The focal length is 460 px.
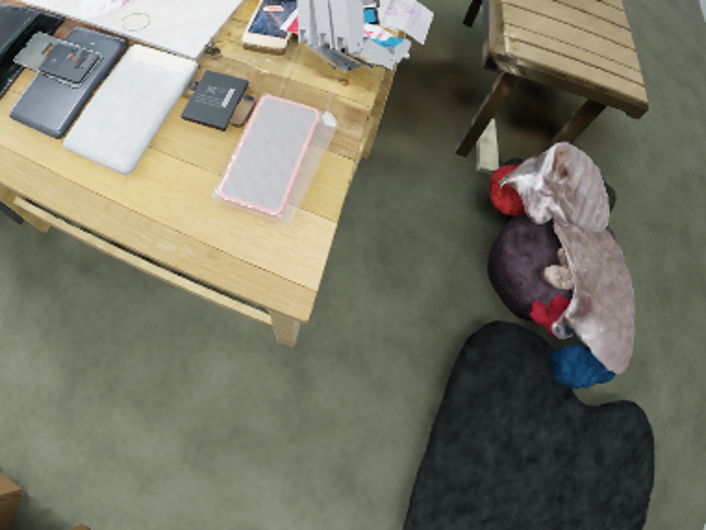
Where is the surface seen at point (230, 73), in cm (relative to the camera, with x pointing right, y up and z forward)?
(-16.8, 26.4, 58.7)

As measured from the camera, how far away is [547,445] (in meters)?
1.076

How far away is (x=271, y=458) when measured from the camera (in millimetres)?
1150

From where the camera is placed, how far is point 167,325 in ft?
3.955

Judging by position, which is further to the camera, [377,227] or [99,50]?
[377,227]

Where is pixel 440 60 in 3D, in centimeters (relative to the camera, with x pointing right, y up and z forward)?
(33.1, 74.0, 156.4)

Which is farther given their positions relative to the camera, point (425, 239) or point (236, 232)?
point (425, 239)

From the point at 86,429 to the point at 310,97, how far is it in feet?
3.595

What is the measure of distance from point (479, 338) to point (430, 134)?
0.694 metres

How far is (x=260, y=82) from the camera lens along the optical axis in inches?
23.12

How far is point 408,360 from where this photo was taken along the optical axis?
1.266 m

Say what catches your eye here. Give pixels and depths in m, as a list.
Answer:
- large white board (176,25): 0.587 m
- rounded rectangular slab (54,112): 0.527 m
- pink phone case (289,145): 0.553 m

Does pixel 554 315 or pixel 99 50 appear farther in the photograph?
pixel 554 315

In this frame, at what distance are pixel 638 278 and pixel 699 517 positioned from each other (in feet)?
3.165

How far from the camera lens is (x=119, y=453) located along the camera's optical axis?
1092mm

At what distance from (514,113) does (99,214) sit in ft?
4.745

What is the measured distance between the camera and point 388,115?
146.8 cm

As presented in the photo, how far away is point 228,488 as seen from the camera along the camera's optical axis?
3.651ft
